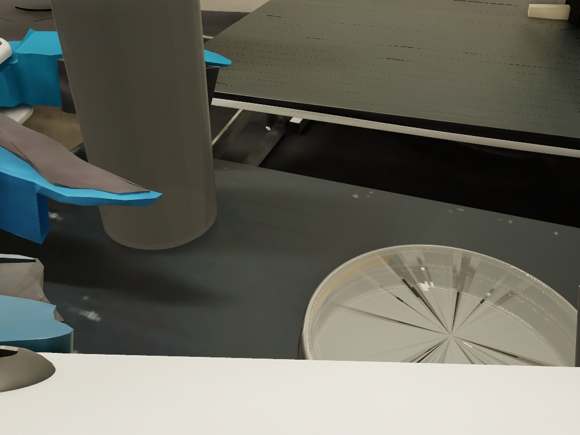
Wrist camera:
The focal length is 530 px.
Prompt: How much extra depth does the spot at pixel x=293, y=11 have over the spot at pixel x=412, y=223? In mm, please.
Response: About 292mm.

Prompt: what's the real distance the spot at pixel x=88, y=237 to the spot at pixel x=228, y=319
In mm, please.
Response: About 84mm.

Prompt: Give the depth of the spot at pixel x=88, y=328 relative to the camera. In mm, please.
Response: About 193mm.

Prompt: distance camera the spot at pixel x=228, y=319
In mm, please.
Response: About 197mm.

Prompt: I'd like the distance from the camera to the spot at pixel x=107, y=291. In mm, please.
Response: About 209mm.

